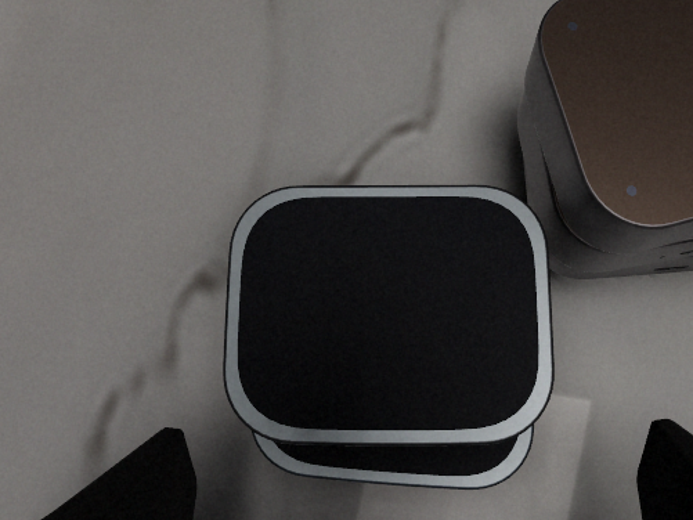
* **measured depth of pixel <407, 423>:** 0.117m
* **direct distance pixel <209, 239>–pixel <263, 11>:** 0.066m
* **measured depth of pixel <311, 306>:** 0.123m
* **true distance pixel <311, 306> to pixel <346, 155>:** 0.064m
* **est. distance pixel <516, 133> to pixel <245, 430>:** 0.099m
